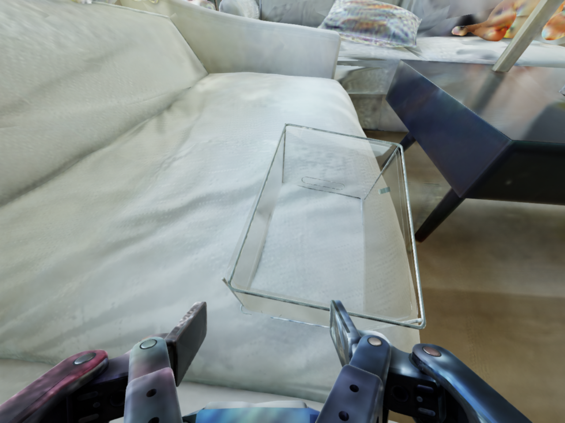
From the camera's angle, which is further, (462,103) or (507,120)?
(462,103)

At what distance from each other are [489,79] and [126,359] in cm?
99.7

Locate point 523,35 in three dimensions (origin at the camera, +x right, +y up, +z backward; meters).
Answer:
(0.722, 0.529, -0.628)

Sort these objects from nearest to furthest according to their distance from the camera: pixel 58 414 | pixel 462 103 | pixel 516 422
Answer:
1. pixel 516 422
2. pixel 58 414
3. pixel 462 103

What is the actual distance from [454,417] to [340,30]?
139.3 cm

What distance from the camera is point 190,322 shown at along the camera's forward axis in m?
0.105

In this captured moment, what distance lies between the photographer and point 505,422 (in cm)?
5.2

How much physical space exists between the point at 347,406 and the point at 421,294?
131 mm

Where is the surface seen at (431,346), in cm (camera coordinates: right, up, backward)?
(5.7, -5.2, -8.0)

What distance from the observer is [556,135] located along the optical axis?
0.388 m

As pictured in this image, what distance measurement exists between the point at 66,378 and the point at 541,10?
113.3cm

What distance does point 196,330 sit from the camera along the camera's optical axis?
0.111 meters

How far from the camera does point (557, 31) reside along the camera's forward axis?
3.331ft

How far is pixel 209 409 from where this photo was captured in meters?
0.060

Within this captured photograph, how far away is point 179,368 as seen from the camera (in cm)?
9.3

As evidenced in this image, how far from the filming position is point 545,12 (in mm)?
588
